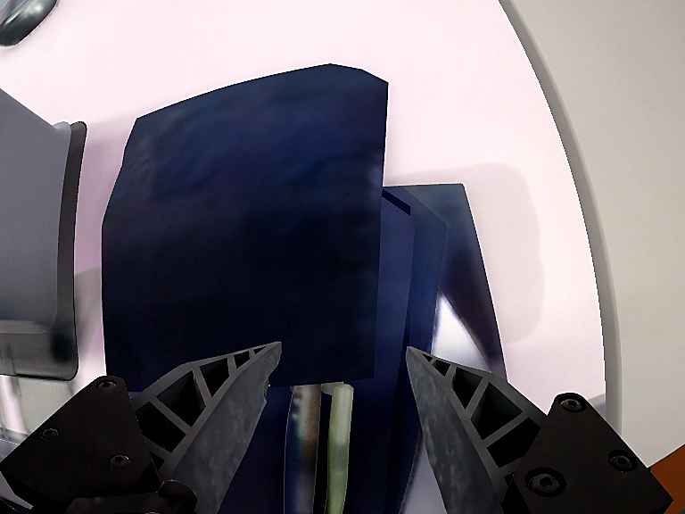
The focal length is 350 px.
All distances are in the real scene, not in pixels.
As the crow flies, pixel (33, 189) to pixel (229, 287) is 15 centimetres.
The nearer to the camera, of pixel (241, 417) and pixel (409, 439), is pixel (241, 417).
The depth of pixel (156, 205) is 16 centimetres.
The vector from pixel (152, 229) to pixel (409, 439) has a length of 17 centimetres.
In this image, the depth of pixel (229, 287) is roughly 15 centimetres.
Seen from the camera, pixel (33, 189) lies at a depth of 16 centimetres.
